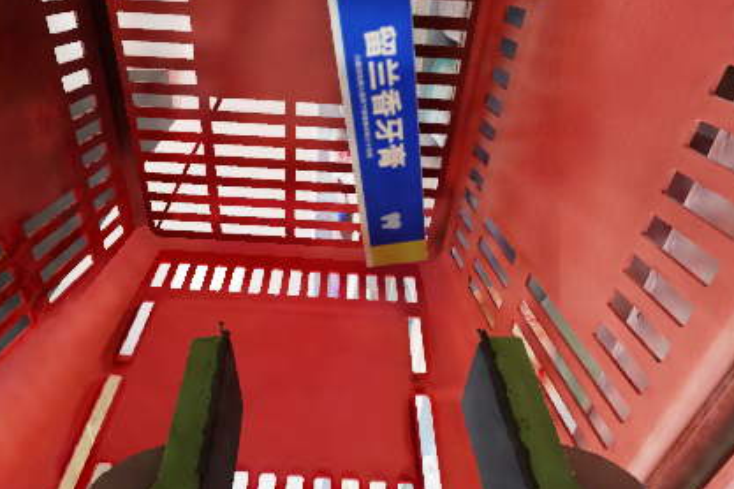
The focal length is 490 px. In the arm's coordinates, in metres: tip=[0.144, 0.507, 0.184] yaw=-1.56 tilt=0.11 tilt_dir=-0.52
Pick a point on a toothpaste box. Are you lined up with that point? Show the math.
Toothpaste box: at (382, 139)
Going straight down, the gripper lands at: (313, 99)
Gap right in the picture ≈ 0.037 m
Gap up in the picture ≈ -0.009 m
Picture right, in the arm's axes = (cos(yaw), sin(yaw)) = (cos(-1.56), sin(-1.56)) = (0.011, -1.000)
Picture up, in the arm's axes = (-sin(yaw), cos(yaw)) = (1.000, 0.011)
Move = gap right * picture right + gap up * picture up = 0.037 * (0.011, -1.000) + (-0.009) * (1.000, 0.011) = (-0.009, -0.037) m
Target = tip + move = (0.144, 0.507) + (-0.009, -0.037) = (0.135, 0.470) m
Length of the move = sqrt((-0.009)^2 + (-0.037)^2) = 0.038 m
Lined up (within 0.02 m)? 0.038 >= 0.02, so no
